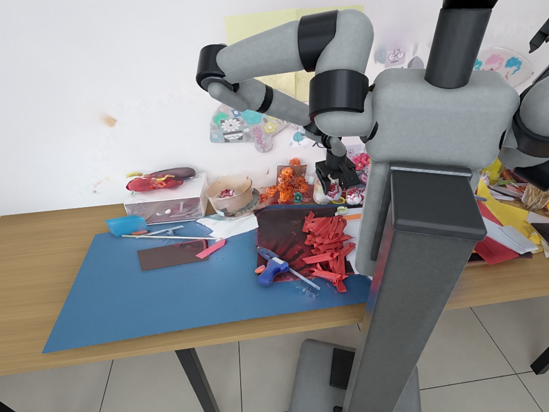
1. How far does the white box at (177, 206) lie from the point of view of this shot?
1085 millimeters
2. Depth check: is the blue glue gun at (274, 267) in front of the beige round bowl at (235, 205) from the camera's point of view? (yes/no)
Yes
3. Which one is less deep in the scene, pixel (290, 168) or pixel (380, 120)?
Pixel (380, 120)
